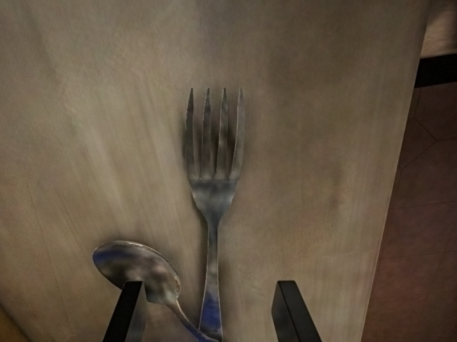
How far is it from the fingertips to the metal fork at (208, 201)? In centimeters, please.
4.2 cm
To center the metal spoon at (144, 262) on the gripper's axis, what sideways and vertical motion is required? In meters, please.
left: 0.042 m; down: 0.025 m
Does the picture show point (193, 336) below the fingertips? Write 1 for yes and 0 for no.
1
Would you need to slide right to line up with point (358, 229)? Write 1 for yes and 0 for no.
1
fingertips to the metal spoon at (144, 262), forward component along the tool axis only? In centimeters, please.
3.9 cm
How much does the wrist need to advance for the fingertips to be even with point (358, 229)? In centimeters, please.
4.0 cm
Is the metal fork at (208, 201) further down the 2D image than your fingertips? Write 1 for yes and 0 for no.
0
